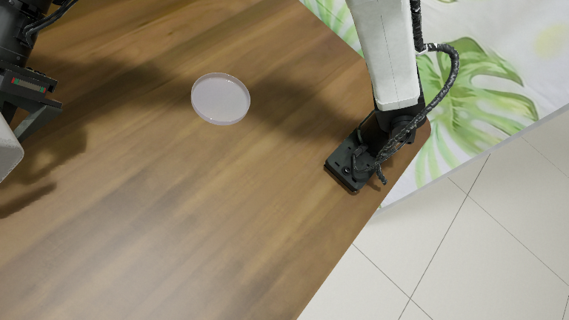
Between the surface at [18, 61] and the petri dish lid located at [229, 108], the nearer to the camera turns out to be the surface at [18, 61].
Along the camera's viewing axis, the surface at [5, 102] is 373 millimeters out.
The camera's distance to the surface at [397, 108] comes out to 453 millimeters.
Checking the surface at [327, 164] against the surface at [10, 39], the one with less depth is the surface at [10, 39].
